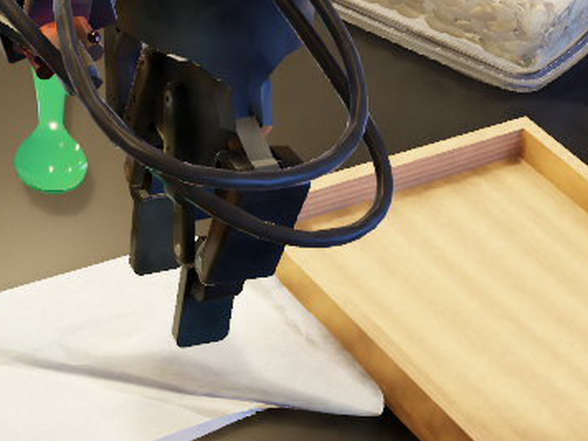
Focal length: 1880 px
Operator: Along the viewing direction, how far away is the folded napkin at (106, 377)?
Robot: 795 millimetres
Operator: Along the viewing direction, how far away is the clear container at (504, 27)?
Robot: 1027 millimetres
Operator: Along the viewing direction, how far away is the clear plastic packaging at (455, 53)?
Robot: 1046 millimetres
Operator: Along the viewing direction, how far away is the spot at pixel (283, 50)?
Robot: 643 millimetres
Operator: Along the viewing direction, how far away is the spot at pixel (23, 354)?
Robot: 795 millimetres
